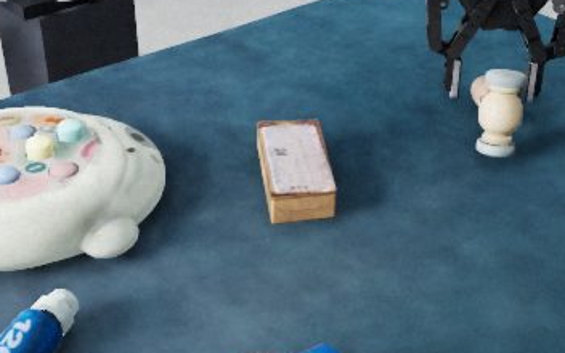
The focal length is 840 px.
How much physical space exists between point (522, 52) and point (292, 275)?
0.461m

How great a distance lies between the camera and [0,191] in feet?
2.017

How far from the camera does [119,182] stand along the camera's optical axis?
0.653 meters

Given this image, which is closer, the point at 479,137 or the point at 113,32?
the point at 479,137

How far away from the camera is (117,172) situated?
0.657 metres

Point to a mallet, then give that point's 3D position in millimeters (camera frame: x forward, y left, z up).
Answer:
(499, 121), at (728, -185, 48)

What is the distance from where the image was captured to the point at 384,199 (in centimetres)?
70.0

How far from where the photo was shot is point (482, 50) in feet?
3.091

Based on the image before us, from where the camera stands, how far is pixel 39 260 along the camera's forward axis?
60.7cm

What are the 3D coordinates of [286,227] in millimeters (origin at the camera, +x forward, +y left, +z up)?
(667, -3, -40)

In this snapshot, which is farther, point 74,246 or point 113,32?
point 113,32

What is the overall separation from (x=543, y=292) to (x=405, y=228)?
113 mm

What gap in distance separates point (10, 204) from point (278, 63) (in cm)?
39.6

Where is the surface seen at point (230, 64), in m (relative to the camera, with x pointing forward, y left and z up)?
(0.910, 0.057, 0.122)

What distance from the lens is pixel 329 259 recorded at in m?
0.634

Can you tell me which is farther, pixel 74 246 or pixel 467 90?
pixel 467 90

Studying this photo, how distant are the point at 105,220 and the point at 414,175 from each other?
27.1cm

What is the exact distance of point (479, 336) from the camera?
570mm
